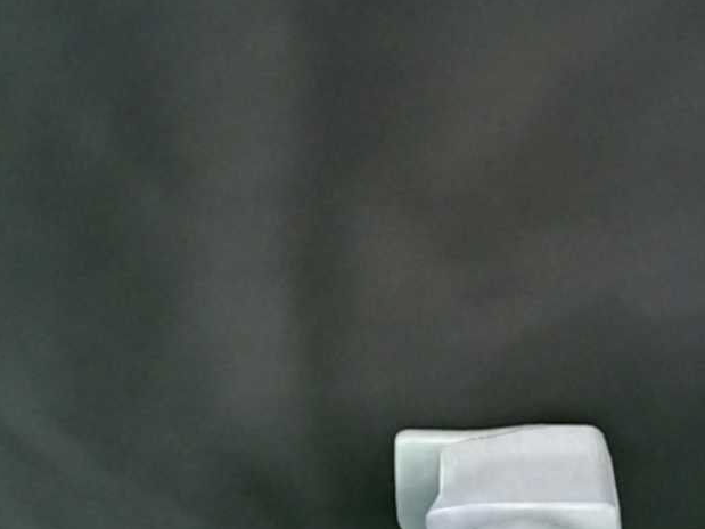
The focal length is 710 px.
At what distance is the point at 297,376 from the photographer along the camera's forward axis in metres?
0.148

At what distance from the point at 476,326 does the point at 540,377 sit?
1.8 cm

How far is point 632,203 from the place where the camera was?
0.387 feet

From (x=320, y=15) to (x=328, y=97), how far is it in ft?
0.046

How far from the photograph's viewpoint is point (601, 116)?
11.2cm

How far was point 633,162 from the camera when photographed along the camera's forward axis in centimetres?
11.4

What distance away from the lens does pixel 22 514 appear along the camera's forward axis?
0.196 meters

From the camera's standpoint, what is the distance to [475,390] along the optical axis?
0.143 meters

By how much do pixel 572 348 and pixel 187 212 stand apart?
0.079 metres

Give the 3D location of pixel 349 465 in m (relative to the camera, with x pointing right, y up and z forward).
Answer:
(-0.002, -0.046, 0.159)

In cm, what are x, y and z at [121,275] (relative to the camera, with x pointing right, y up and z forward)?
(-4.9, -0.3, 14.4)

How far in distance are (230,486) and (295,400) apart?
0.036 m

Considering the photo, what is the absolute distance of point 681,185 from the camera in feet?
0.376

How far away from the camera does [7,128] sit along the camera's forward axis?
0.436 feet

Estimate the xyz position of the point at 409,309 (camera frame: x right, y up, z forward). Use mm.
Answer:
(11, -9, 136)

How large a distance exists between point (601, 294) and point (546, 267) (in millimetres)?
13

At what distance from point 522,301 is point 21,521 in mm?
169

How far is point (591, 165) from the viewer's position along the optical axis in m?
0.116
